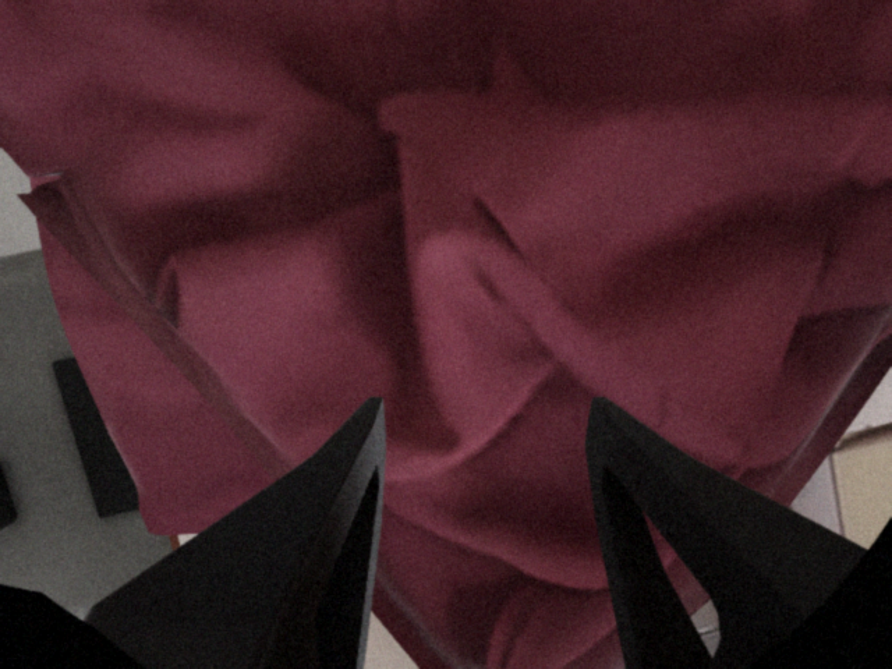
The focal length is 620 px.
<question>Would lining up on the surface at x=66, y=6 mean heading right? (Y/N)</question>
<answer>N</answer>
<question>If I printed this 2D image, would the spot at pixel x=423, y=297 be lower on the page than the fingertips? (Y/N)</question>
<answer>N</answer>
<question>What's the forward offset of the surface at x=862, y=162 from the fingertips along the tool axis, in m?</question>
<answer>0.051m</answer>
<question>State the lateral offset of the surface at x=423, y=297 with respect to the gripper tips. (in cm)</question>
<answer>left: 1.4cm</answer>
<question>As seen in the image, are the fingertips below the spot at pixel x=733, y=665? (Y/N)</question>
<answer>N</answer>
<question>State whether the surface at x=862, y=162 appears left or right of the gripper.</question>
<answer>right</answer>
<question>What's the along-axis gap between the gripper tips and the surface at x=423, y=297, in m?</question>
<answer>0.028m</answer>
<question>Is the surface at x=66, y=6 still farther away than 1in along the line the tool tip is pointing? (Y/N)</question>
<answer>Y</answer>
